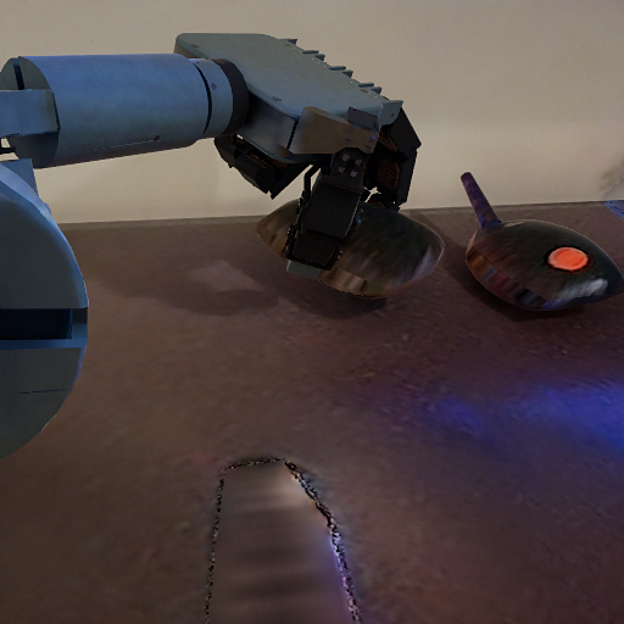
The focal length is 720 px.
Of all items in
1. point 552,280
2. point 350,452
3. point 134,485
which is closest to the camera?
point 134,485

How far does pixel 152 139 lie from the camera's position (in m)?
0.349

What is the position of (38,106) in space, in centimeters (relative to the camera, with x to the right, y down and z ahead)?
(-11.3, -8.5, 29.6)

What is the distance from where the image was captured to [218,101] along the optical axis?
373 mm

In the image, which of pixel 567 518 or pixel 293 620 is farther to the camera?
pixel 567 518

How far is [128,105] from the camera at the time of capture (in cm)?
32.7

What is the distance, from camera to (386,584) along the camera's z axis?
32.6cm

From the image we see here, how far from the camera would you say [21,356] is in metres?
0.147

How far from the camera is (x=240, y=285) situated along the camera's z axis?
1.749 ft

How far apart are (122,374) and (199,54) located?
19.6 centimetres

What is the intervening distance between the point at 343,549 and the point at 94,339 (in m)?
0.227

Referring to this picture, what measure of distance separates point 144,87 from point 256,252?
25.0cm

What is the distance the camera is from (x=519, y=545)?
0.346 m

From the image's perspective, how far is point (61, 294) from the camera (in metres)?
0.148

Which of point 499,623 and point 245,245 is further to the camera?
point 245,245

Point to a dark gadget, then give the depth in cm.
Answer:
[519, 277], 50.2 cm

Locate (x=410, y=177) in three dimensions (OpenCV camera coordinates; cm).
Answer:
(7.3, -10.0, 52.9)

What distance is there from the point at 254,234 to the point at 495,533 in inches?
13.13
